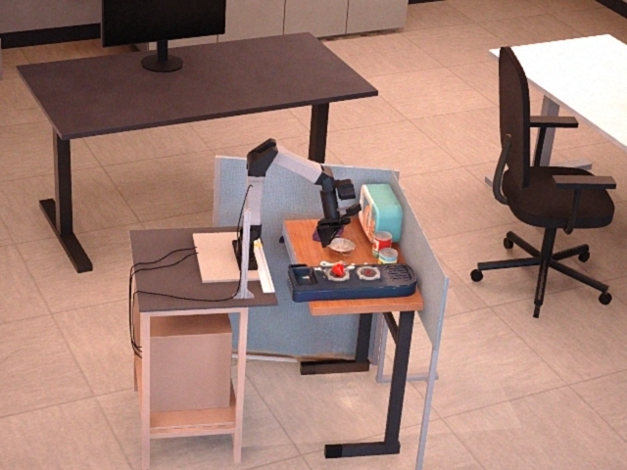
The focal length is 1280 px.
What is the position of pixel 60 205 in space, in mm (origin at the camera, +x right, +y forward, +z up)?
(-1163, 5899, 137)

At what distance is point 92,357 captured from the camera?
17.203 feet

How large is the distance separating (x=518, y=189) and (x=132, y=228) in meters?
1.837

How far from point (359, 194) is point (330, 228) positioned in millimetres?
418

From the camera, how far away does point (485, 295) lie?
5.851 meters

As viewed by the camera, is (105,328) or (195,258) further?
(105,328)

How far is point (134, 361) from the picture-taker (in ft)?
16.394

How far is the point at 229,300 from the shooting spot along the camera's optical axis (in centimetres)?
439.5

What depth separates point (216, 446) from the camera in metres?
4.823

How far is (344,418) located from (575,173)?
1.719 meters

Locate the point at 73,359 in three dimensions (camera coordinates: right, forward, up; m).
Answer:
(-0.974, 5.224, -0.508)

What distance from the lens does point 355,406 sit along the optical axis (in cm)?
508.2

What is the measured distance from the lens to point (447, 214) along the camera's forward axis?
6.471 meters

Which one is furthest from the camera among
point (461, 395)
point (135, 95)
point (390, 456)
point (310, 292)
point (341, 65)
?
point (341, 65)

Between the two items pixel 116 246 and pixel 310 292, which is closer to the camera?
pixel 310 292

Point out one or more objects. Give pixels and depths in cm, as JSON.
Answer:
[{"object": "teal toy microwave", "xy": [375, 217], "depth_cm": 469.7}, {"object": "dark toy stove", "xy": [400, 285], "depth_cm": 445.3}, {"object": "tomato sauce can", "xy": [385, 240], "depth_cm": 464.0}]

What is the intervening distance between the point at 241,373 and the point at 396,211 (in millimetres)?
820

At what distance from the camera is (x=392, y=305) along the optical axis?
174.56 inches
